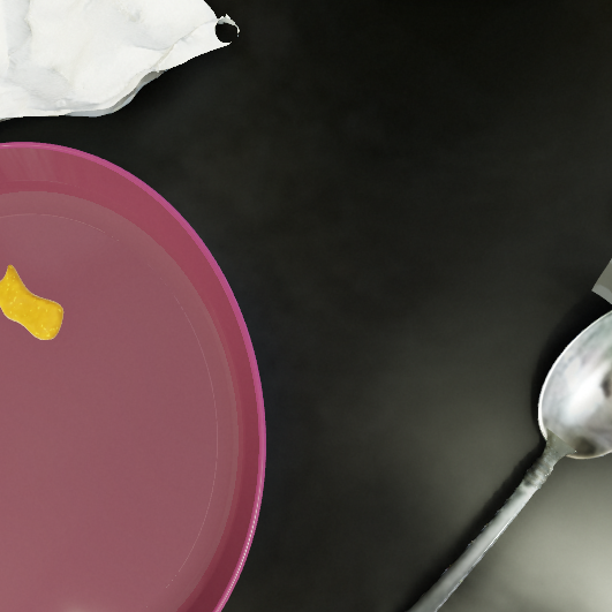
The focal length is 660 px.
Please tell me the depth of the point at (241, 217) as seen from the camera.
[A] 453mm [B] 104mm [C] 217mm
C
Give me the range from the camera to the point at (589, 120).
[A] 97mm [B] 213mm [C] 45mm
B
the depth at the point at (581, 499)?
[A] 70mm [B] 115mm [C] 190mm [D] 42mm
C
